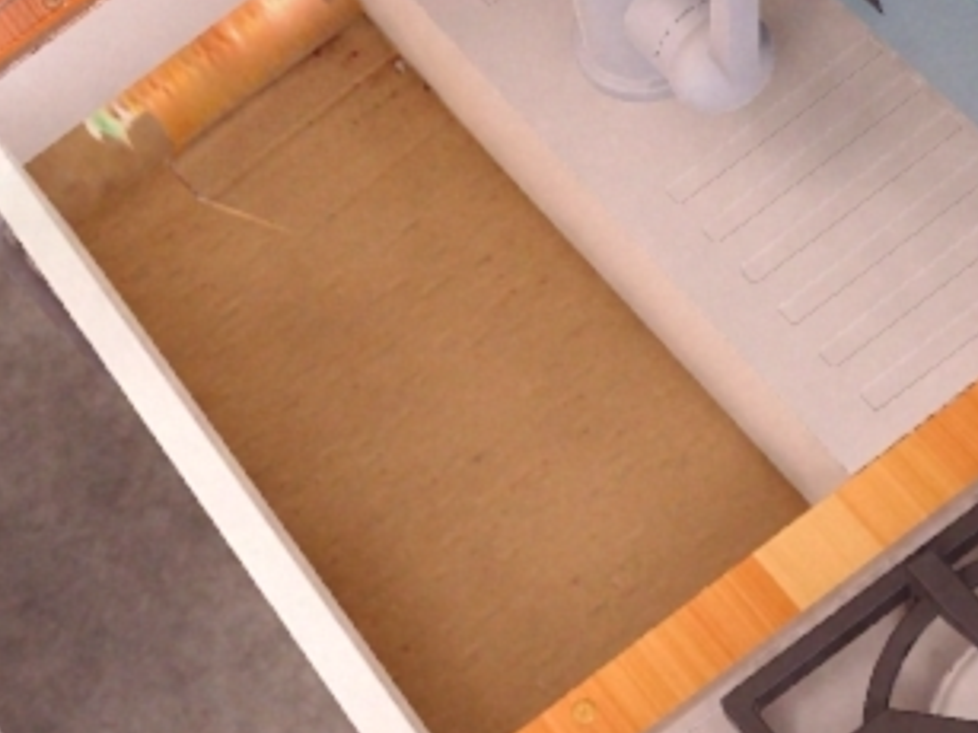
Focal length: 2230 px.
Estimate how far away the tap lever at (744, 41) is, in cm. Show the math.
Real size ≈ 2.9 cm
Edge pixels: (692, 9), (773, 60)
Size in the image = sqrt((773 - 692)^2 + (60 - 9)^2) = 96 px
Depth = focal length * real size / size in the image = 2230 * 2.9 / 96 = 67.4 cm
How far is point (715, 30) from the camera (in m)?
0.643
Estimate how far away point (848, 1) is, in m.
0.660
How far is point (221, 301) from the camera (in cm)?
86.8
